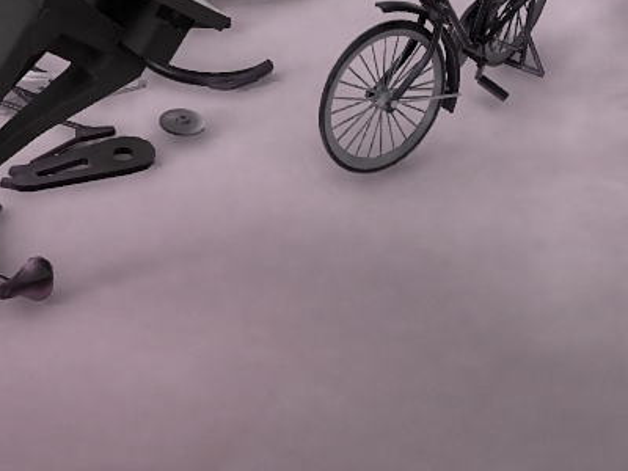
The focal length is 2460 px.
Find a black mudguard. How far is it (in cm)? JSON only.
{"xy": [214, 80], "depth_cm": 105.2}
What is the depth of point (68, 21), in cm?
84.2
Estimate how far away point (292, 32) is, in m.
1.10
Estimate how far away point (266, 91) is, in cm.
105.5
